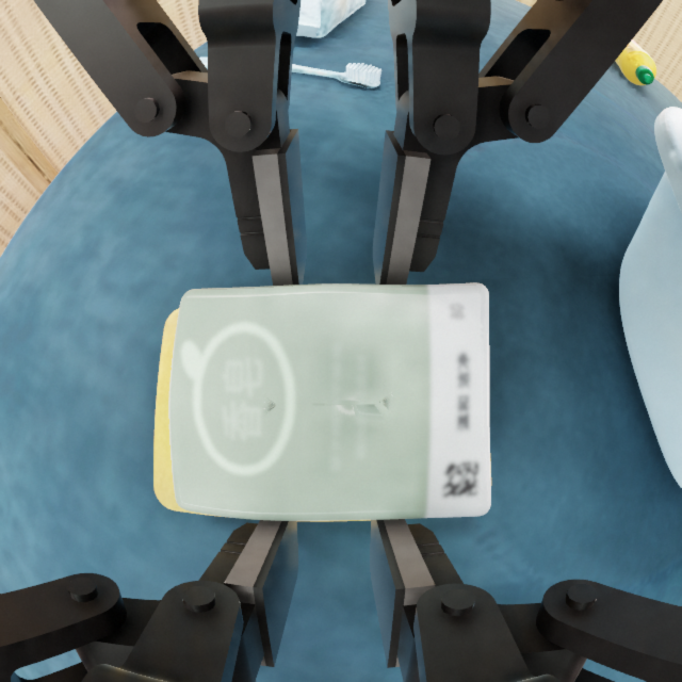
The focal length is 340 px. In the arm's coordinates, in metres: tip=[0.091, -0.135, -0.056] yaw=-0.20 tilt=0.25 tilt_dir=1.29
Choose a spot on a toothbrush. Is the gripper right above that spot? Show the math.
Toothbrush: at (359, 77)
Going straight down, the gripper lands at: (333, 517)
Error right in the picture ≈ 0.015 m
Error up in the picture ≈ 0.256 m
Picture right, in the arm's axes = (cos(yaw), sin(yaw)) = (cos(-0.20), sin(-0.20)) = (0.980, -0.199)
Picture up, in the arm's axes = (-sin(yaw), cos(yaw)) = (0.199, 0.980)
Move = error right × picture right + error up × picture up = 0.015 × (0.980, -0.199) + 0.256 × (0.199, 0.980) = (0.066, 0.248) m
Target = tip + move = (0.091, -0.135) + (0.066, 0.248) = (0.157, 0.113) m
Distance to move = √(0.066² + 0.248²) = 0.257 m
Lined up (within 0.02 m)? 0.257 ≥ 0.02, so no
